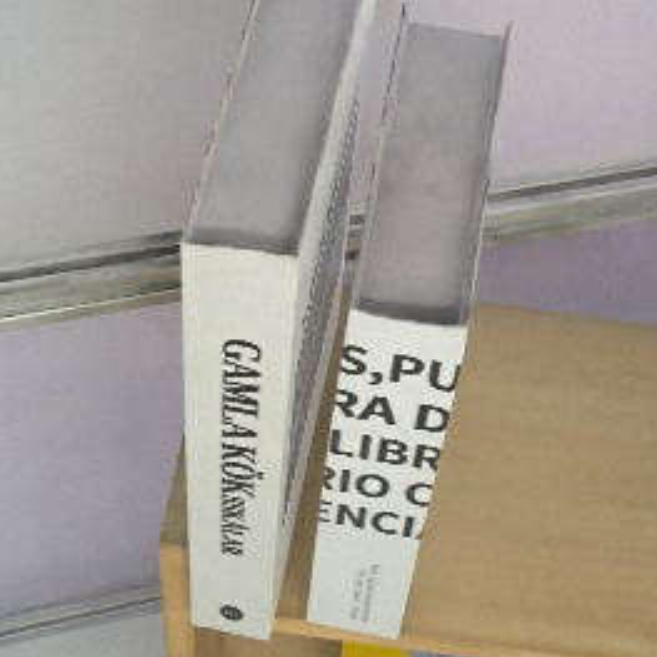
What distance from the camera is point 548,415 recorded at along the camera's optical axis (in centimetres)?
65.9

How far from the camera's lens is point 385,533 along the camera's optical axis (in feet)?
1.682

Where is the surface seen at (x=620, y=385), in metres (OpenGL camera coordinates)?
(0.148, -0.029, -0.674)

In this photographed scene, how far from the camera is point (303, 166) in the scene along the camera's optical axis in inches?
16.13

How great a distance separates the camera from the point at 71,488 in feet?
3.109

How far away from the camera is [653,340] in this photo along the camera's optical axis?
0.695m

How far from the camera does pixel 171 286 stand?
76.8 centimetres

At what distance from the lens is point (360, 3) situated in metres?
0.456

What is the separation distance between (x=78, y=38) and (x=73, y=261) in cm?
14.8

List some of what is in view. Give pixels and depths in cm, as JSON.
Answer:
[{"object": "white book", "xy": [390, 395], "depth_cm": 44.3}]

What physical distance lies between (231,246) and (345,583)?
0.210 metres

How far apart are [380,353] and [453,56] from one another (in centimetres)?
13.6

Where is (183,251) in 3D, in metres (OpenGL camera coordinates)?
(-0.042, 0.023, -0.385)

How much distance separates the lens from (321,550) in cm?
53.1
